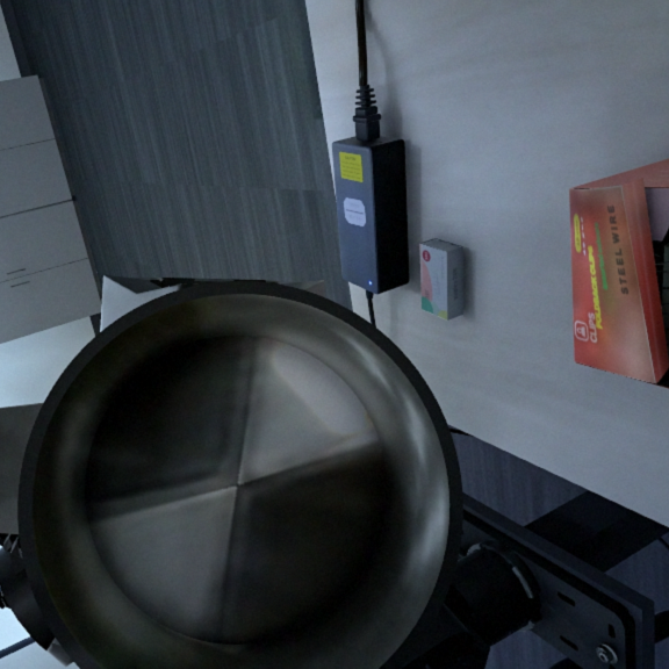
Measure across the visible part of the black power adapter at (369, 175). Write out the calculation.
True span ≈ 16.6 cm
Edges: (366, 84), (373, 296)
Apparent span = √((373 − 366)² + (296 − 84)²) = 212 px
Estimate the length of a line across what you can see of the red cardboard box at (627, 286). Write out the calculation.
True span ≈ 9.6 cm
Edges: (627, 171), (627, 377)
Apparent span = 377 − 171 = 206 px
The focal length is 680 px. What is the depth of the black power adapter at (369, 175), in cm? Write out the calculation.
Distance from the camera = focal length × true span / apparent span = 680 × 16.6 / 212 = 53.2 cm
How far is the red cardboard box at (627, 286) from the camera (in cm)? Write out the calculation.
Distance from the camera = focal length × true span / apparent span = 680 × 9.6 / 206 = 31.7 cm
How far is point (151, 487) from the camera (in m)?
0.13
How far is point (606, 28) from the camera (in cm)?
35.7
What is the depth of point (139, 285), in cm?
18.4
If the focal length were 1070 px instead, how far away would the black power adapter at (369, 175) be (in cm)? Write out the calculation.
Distance from the camera = focal length × true span / apparent span = 1070 × 16.6 / 212 = 83.8 cm
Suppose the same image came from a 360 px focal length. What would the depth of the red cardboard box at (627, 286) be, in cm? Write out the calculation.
Distance from the camera = focal length × true span / apparent span = 360 × 9.6 / 206 = 16.8 cm
